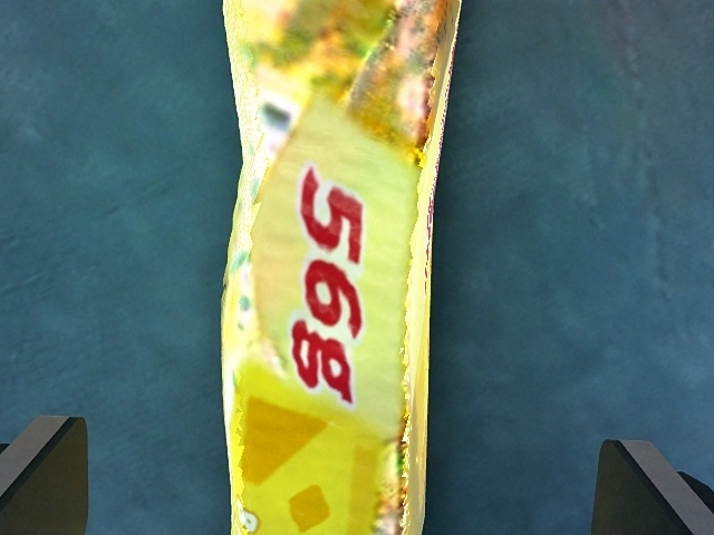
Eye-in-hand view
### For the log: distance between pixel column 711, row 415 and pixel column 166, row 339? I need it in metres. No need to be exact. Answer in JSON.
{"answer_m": 0.16}

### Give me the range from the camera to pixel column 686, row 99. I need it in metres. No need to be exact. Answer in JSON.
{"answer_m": 0.24}

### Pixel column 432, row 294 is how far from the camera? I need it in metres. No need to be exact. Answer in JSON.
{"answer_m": 0.25}

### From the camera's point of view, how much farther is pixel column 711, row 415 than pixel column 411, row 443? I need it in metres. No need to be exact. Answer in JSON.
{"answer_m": 0.05}

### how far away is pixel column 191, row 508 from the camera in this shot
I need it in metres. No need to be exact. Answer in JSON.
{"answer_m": 0.26}

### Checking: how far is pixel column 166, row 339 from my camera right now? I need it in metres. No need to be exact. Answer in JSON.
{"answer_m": 0.25}

